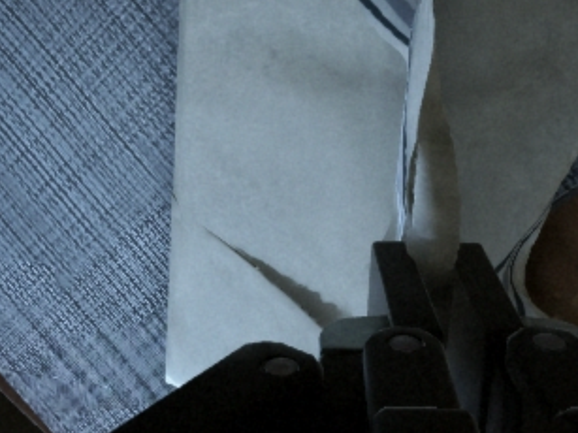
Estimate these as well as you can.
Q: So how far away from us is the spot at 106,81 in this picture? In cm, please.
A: 27.5
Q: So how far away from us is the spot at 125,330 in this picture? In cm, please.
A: 30.6
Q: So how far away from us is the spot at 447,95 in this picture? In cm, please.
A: 23.1
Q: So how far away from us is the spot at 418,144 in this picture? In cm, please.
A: 16.4
